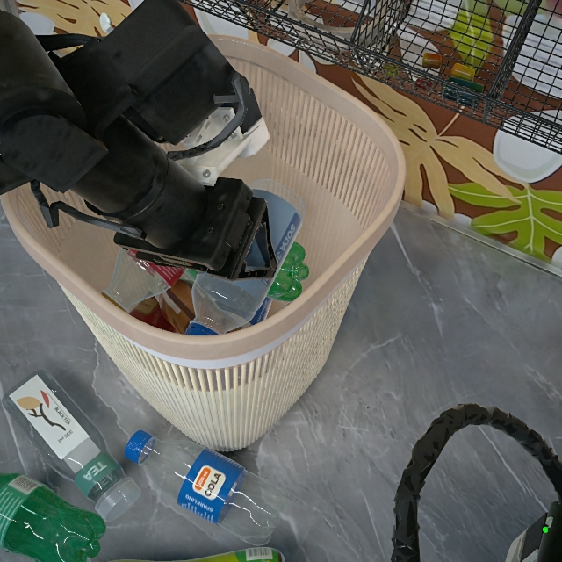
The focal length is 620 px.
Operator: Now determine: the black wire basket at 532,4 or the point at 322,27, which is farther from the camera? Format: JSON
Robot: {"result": "point at 322,27"}
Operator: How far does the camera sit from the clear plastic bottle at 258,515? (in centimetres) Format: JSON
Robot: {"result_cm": 54.8}
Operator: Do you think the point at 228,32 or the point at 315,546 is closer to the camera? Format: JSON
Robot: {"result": "point at 315,546"}
